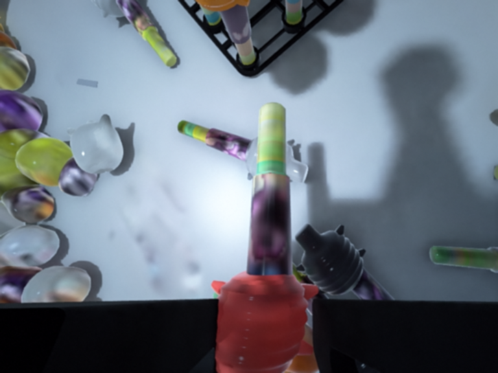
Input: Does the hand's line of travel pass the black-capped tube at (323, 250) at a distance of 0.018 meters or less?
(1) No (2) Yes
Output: 1
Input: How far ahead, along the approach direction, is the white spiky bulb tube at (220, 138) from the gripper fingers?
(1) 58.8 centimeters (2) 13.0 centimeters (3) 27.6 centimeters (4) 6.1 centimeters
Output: 4
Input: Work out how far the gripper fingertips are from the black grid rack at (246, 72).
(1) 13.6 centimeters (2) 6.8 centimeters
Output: 1
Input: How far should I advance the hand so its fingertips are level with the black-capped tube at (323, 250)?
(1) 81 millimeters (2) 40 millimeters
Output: 2
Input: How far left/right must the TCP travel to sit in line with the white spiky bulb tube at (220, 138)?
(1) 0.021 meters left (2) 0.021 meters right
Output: 1
